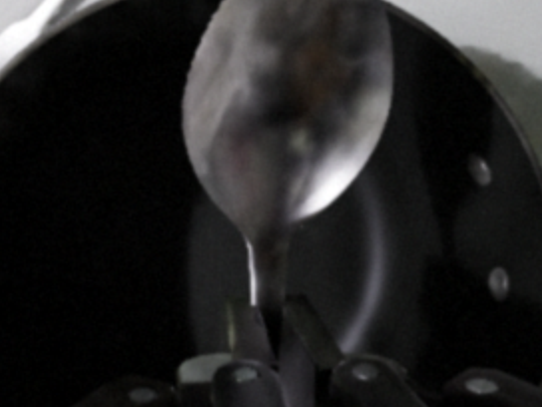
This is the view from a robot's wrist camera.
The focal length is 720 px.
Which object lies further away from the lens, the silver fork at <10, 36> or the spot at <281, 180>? I think the silver fork at <10, 36>.
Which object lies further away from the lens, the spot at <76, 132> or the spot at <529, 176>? I think the spot at <76, 132>.
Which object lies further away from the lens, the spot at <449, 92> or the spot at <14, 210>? I think the spot at <14, 210>.
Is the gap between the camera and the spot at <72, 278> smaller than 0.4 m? yes
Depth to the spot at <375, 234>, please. Close to 0.326 m.
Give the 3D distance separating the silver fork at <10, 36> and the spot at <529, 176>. Just about 0.202 m.
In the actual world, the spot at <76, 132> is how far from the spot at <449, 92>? Close to 0.151 m.
